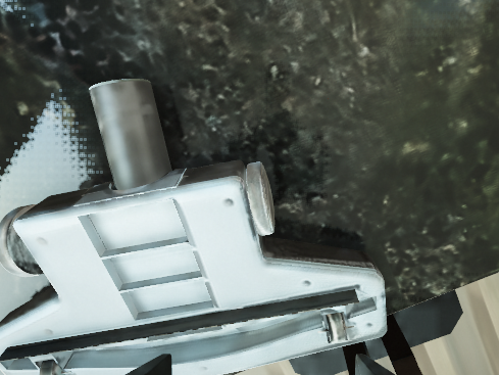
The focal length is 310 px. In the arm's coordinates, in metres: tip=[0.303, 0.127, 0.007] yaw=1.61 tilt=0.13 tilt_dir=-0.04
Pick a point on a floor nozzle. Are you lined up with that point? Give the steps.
Floor nozzle: pixel (226, 310)
Going straight down, the gripper lands at: (269, 273)
Error right in the image ≈ -0.025 m
Error up in the image ≈ -0.024 m
Image right, in the arm's axes = (cos(yaw), sin(yaw)) = (cos(1.61), sin(1.61)) = (-0.039, 0.999)
Image up, in the arm's axes = (-sin(yaw), cos(yaw)) = (-0.999, -0.039)
Move = error right × image right + error up × image up = -0.025 × (-0.039, 0.999) + (-0.024) × (-0.999, -0.039) = (0.025, -0.024) m
New position = tip + move = (0.303, 0.127) + (0.025, -0.024) = (0.328, 0.103) m
Distance to move = √(0.025² + (-0.024)²) = 0.035 m
Lined up (within 0.02 m)? 0.035 ≥ 0.02, so no
